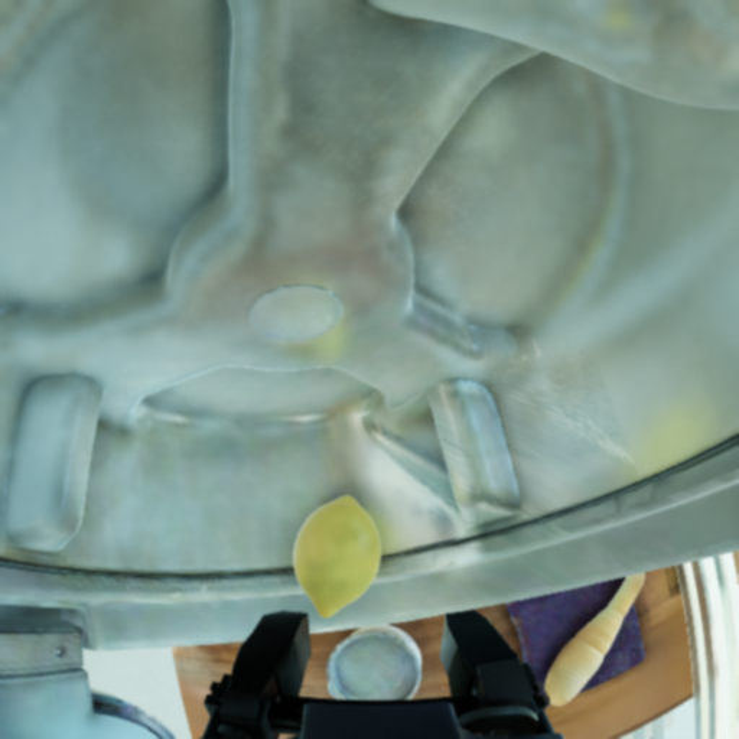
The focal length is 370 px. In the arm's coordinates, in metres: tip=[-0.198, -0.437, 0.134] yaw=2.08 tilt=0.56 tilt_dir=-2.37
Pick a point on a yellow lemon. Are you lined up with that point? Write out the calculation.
Yellow lemon: pixel (332, 562)
Going straight down, the gripper lands at: (392, 603)
Error right in the picture: about -0.019 m
Error up in the picture: about 0.027 m
Picture right, in the arm's axes = (cos(yaw), sin(yaw)) = (cos(2.08), sin(2.08)) = (-0.487, 0.873)
Picture up, in the arm's axes = (-sin(yaw), cos(yaw)) = (-0.873, -0.487)
Move = error right * picture right + error up * picture up = -0.019 * (-0.487, 0.873) + 0.027 * (-0.873, -0.487) = (-0.014, -0.030) m
Goal = tip + move = (-0.198, -0.437) + (-0.014, -0.030) = (-0.212, -0.467) m
Length of the move = sqrt((-0.014)^2 + (-0.030)^2) = 0.033 m
Lined up (within 0.02 m)? 0.033 >= 0.02, so no
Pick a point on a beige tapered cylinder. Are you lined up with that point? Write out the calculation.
Beige tapered cylinder: pixel (562, 676)
Going straight down, the gripper lands at: (392, 603)
Error right in the picture: about 0.111 m
Error up in the picture: about -0.072 m
Picture right, in the arm's axes = (cos(yaw), sin(yaw)) = (cos(2.08), sin(2.08)) = (-0.487, 0.873)
Picture up, in the arm's axes = (-sin(yaw), cos(yaw)) = (-0.873, -0.487)
Move = error right * picture right + error up * picture up = 0.111 * (-0.487, 0.873) + (-0.072) * (-0.873, -0.487) = (0.009, 0.132) m
Goal = tip + move = (-0.198, -0.437) + (0.009, 0.132) = (-0.189, -0.305) m
Length of the move = sqrt(0.009^2 + 0.132^2) = 0.132 m
Lined up (within 0.02 m)? 0.132 >= 0.02, so no
